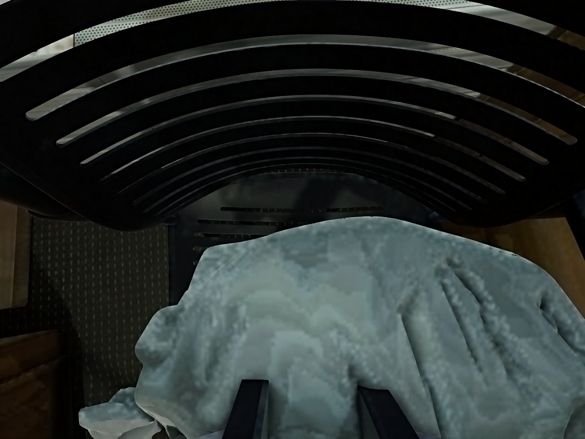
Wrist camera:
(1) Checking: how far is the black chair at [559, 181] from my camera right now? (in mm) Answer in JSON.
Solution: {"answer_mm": 233}
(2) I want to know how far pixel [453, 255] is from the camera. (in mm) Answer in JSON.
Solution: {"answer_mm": 94}
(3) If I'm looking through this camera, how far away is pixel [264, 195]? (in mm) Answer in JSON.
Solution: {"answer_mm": 506}
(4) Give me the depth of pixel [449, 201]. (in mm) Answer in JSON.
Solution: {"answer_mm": 336}
